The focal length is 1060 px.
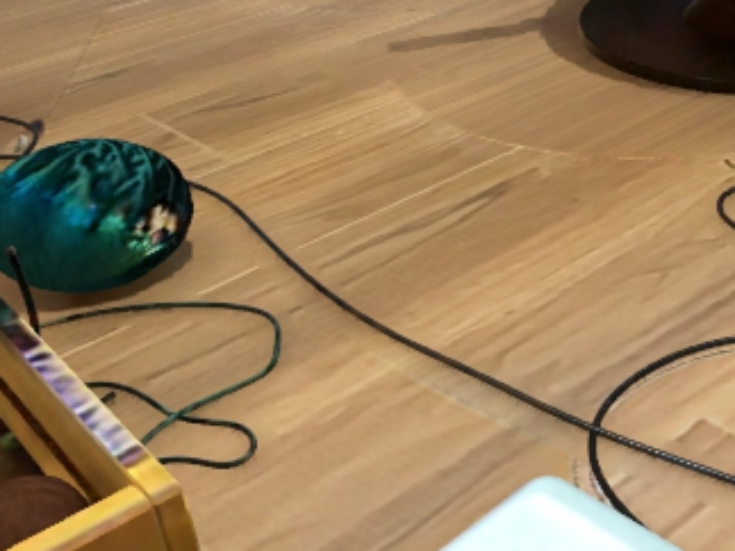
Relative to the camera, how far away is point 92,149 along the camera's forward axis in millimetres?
637

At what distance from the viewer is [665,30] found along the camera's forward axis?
0.91 m

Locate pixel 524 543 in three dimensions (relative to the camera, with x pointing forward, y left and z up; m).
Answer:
(0.396, -0.060, -0.102)

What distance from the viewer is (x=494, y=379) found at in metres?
0.53

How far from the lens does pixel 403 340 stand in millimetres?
567

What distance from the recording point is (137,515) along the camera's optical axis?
331 millimetres

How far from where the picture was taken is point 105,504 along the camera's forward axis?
0.34 meters

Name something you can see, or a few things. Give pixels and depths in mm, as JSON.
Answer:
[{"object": "green yarn ball", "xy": [55, 208], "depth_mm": 618}, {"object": "round wooden stool", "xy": [647, 23], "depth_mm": 927}]

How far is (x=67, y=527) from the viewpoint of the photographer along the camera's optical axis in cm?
32.9

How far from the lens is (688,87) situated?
0.82 meters
